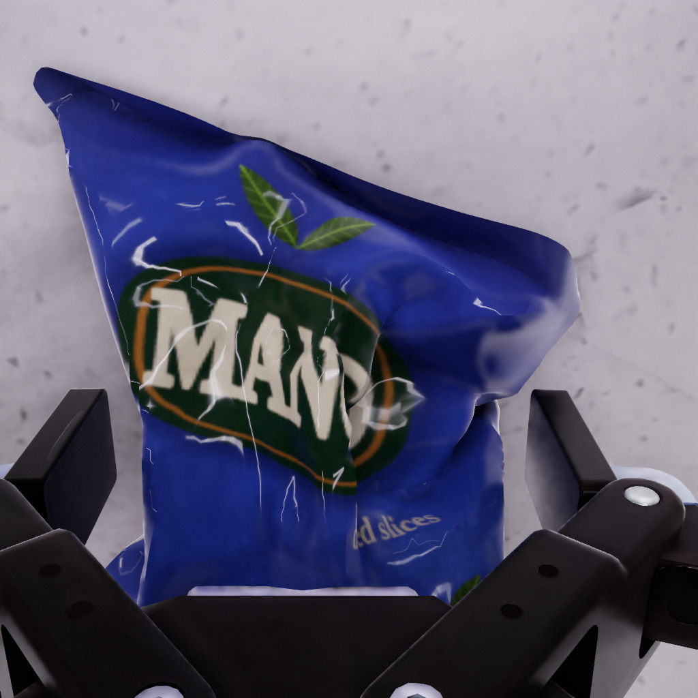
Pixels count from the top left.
- Relative to the claw's center line in the wrist camera, how far up or down is point 659,144?
- Estimate: 0.051 m up.
- which direction should the robot hand go, and how much, to face point 67,320 straight on
- Approximately 0.063 m to the left and 0.009 m up.
- Is point 67,320 beyond where the jaws end up after a 0.064 m advance along their pointing direction?
- no
- What is the depth gap between the gripper fingertips and point 60,69, along the approach direction only?
- 0.029 m forward.
- How much farther forward along the gripper's axis is point 659,144 than the fingertips?
- 0.028 m along the approach axis.
- the move, not forward, that aims the claw at point 60,69?
- 0.057 m to the left and 0.067 m up, roughly.
